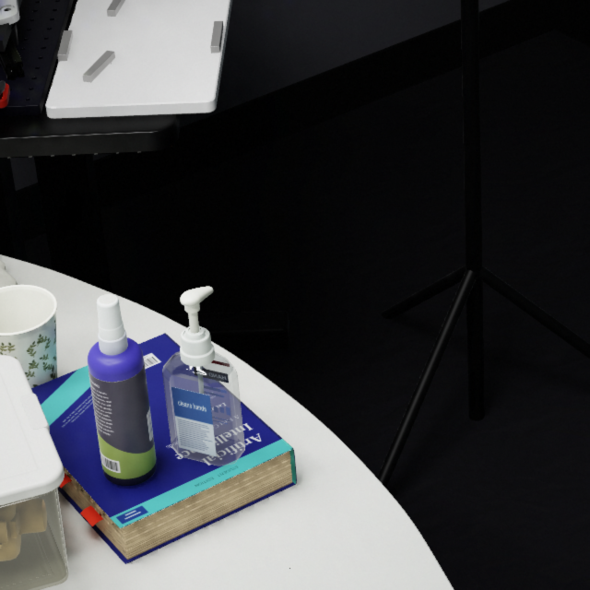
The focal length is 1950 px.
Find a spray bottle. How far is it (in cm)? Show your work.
Location: (130, 385)
Endpoints: (95, 416), (150, 409)
Span in the image = sqrt((150 - 95)^2 + (416 - 409)^2) = 55 px
Actual span: about 4.9 cm
Distance = focal length * actual span / span in the image = 1950 * 4.9 / 55 = 173.7 cm
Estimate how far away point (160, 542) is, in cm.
176.8
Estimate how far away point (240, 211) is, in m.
3.619
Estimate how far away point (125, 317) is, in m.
2.081
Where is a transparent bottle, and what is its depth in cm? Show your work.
Location: (195, 415)
Endpoints: (166, 412), (240, 404)
Span in the image = sqrt((240 - 166)^2 + (412 - 404)^2) = 74 px
Actual span: about 7.0 cm
Distance = focal length * actual span / span in the image = 1950 * 7.0 / 74 = 184.5 cm
